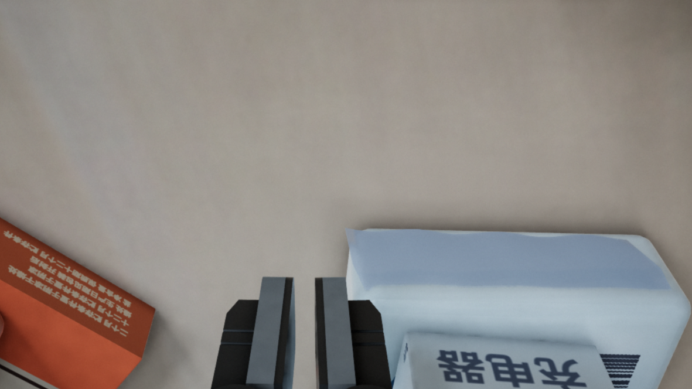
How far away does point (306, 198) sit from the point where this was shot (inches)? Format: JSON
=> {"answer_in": 10.3}
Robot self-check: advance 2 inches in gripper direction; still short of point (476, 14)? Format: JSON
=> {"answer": true}
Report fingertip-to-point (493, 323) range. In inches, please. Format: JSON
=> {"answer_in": 3.3}
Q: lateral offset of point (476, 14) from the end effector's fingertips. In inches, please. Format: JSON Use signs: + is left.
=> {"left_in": -1.9}
